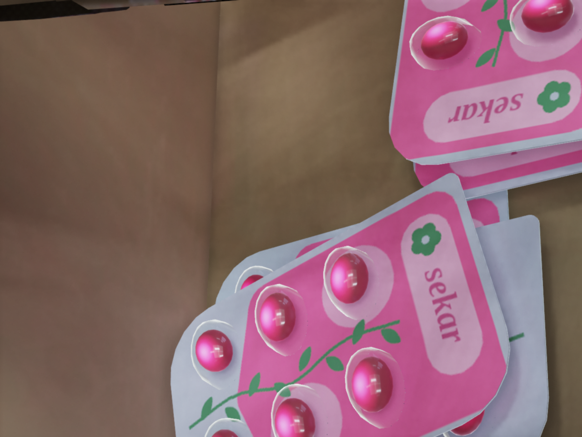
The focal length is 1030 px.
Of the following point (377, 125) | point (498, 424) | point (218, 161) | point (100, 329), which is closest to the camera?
point (498, 424)

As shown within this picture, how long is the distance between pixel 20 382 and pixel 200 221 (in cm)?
11.9

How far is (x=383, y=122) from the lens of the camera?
36.2 centimetres

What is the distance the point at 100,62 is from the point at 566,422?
7.74 inches

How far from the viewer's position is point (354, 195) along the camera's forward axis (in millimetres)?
357

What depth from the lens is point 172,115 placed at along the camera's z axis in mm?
393

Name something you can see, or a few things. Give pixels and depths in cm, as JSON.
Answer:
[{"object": "pink capsule blister pack", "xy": [273, 348], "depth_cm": 31.5}]

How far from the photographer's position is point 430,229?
302 mm

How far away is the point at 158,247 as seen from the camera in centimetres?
36.4

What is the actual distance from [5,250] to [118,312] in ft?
0.168

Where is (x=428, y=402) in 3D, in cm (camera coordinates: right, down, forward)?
(3.7, 5.0, 28.0)

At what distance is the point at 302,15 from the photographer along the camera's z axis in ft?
1.352

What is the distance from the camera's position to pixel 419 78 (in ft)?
1.077

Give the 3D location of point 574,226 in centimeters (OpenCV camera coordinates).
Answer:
(8.3, 0.2, 30.0)

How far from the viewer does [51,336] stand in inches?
12.04

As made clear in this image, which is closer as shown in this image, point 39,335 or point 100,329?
point 39,335

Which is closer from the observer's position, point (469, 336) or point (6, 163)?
point (469, 336)

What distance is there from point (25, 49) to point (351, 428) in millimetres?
155
